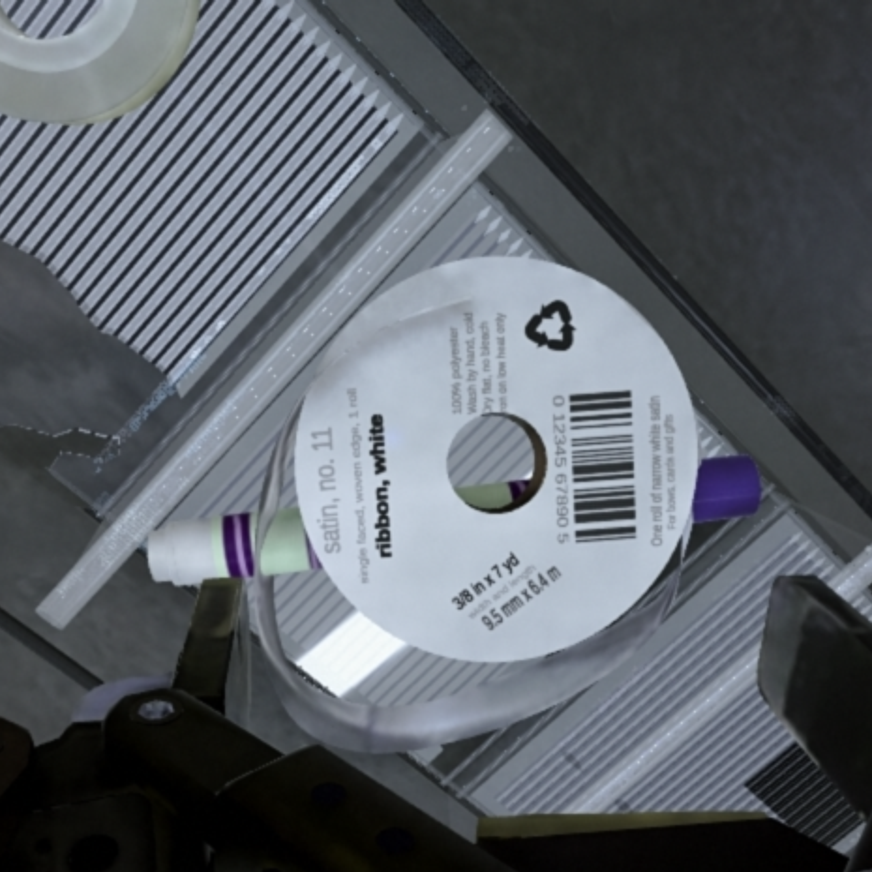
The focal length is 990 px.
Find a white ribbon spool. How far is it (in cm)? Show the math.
Position in the image: (507, 327)
Edge pixels: (264, 481), (689, 536)
Apparent size = √((689 - 264)² + (536 - 481)²) = 429 px
True size ≈ 9.0 cm
Distance = focal length · true size / apparent size = 990 · 9.0 / 429 = 20.8 cm
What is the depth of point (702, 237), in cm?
21.7
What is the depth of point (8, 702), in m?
0.252
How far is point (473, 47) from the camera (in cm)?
20.1
